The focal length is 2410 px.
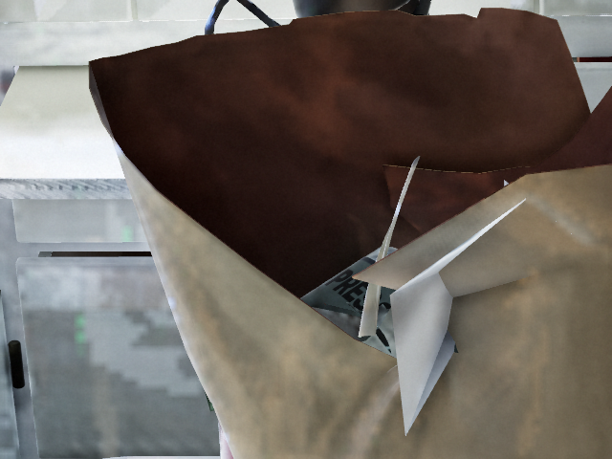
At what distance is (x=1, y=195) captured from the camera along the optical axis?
5.652 ft

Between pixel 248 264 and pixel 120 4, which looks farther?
pixel 120 4

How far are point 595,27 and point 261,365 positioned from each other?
710 millimetres

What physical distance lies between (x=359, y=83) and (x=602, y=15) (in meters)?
0.676

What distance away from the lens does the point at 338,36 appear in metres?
1.162

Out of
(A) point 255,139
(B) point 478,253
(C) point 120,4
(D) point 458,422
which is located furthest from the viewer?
(C) point 120,4

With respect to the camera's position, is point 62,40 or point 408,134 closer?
point 408,134

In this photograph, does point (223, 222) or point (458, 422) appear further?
point (223, 222)

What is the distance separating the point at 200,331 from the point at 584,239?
0.264 metres

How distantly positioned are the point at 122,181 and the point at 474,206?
743mm

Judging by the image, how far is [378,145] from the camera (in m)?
1.188

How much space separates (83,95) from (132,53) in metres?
0.673

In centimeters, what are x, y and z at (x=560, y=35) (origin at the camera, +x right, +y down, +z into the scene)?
(12.0, -9.1, 113.5)

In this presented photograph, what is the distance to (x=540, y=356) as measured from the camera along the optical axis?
106.6 cm

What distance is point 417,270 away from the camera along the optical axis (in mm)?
1043

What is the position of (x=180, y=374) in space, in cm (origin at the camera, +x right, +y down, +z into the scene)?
(-10.2, 11.8, 196.4)

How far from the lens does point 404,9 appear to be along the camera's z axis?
1.434m

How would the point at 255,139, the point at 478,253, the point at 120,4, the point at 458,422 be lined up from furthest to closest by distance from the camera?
1. the point at 120,4
2. the point at 255,139
3. the point at 458,422
4. the point at 478,253

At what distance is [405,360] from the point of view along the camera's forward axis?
3.461 feet

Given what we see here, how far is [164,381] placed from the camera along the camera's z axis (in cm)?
196.8

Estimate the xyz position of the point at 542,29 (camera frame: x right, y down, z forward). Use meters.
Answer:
(0.112, -0.095, 1.138)

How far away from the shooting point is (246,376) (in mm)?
1207

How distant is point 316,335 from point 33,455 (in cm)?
92.5
